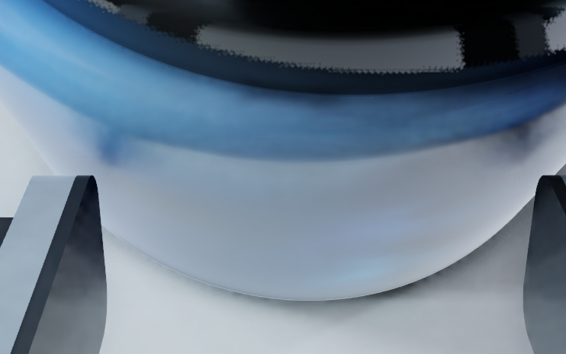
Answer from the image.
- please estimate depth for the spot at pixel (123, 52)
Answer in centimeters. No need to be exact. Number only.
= 10
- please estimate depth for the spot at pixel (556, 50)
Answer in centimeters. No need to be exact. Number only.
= 10
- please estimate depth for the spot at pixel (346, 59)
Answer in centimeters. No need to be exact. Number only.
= 9
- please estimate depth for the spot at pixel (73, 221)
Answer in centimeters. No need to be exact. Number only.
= 12
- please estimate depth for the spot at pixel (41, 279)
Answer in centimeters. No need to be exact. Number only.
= 11
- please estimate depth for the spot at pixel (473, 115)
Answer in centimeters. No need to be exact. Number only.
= 10
